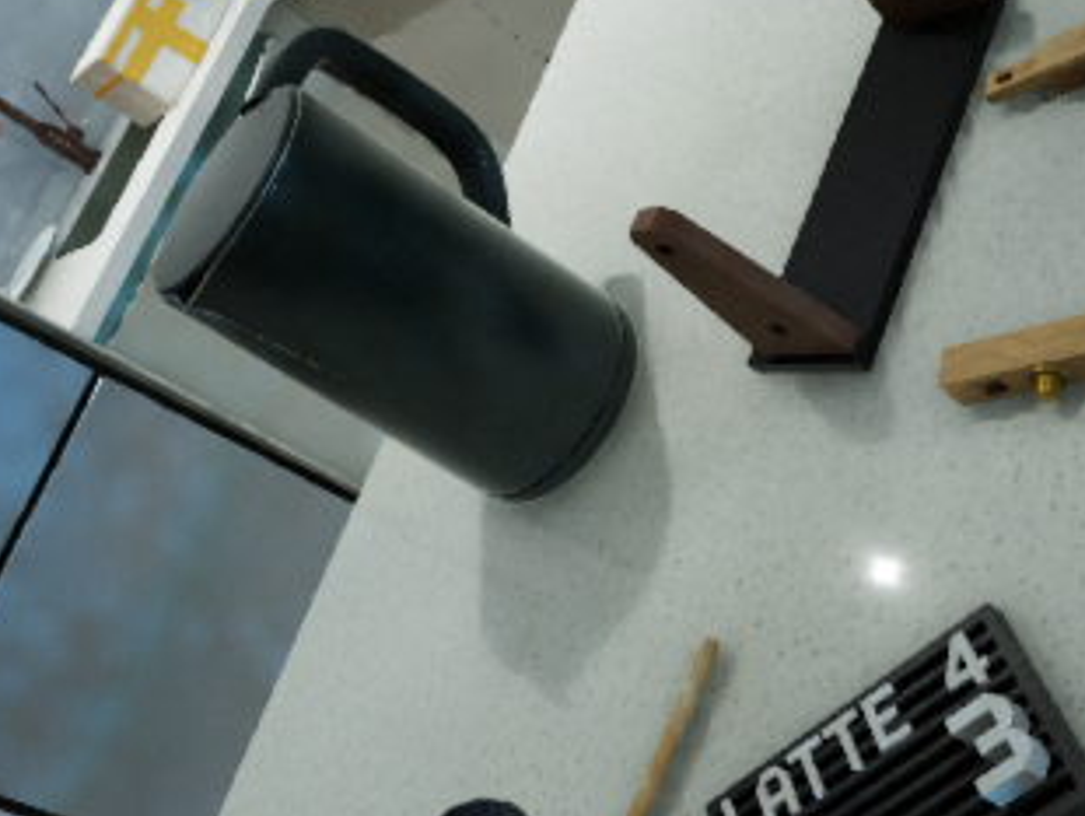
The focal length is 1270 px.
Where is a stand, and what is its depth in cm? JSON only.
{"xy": [929, 1], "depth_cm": 63.1}
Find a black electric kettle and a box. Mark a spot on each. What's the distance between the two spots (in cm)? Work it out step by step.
Black electric kettle: at (341, 316), depth ≈ 62.5 cm
Box: at (127, 68), depth ≈ 208.4 cm
Difference in the image plane ≈ 69.7 cm
Depth difference = 208.4 − 62.5 = 145.9 cm
Total distance = √(difference in the image plane² + depth difference²) = √(69.7² + 145.9²) = 161.7 cm
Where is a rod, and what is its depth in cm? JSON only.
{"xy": [652, 786], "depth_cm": 53.3}
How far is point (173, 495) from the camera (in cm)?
203.6
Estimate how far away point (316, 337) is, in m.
0.63
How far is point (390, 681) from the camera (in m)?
0.75
